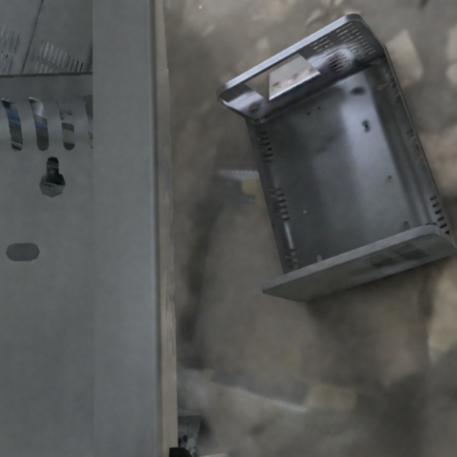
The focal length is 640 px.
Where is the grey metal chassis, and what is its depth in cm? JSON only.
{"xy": [369, 217], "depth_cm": 72.7}
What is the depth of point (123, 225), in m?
0.086
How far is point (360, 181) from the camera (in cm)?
74.2
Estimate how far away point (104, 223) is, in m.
0.087
